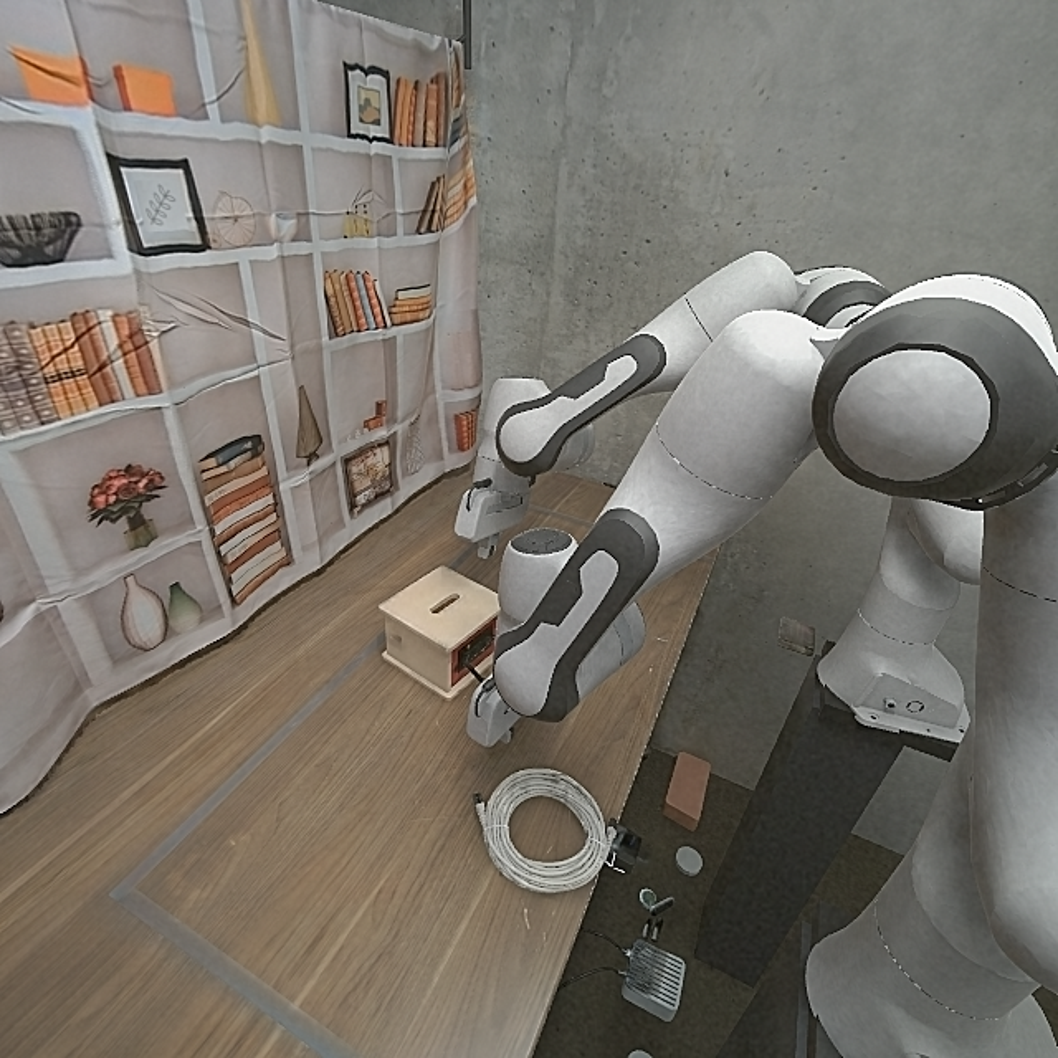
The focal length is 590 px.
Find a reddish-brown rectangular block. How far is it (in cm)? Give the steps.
Location: (685, 809)
Edges: (677, 823), (697, 757)
Apparent size = sqrt((697 - 677)^2 + (823 - 757)^2) = 69 px
Actual size: about 21.0 cm
Depth = focal length * actual size / apparent size = 590 * 21.0 / 69 = 179.6 cm
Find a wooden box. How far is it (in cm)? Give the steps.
Location: (424, 619)
Edges: (410, 675), (472, 580)
Apparent size = sqrt((472 - 410)^2 + (675 - 580)^2) = 113 px
Actual size: about 18.2 cm
Depth = focal length * actual size / apparent size = 590 * 18.2 / 113 = 95.0 cm
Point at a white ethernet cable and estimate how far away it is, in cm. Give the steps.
Location: (533, 873)
Edges: (519, 770), (578, 887)
Apparent size = sqrt((578 - 519)^2 + (887 - 770)^2) = 131 px
Actual size: about 15.9 cm
Depth = focal length * actual size / apparent size = 590 * 15.9 / 131 = 71.6 cm
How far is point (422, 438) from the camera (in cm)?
141.0
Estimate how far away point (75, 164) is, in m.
0.612
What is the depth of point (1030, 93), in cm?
95.8
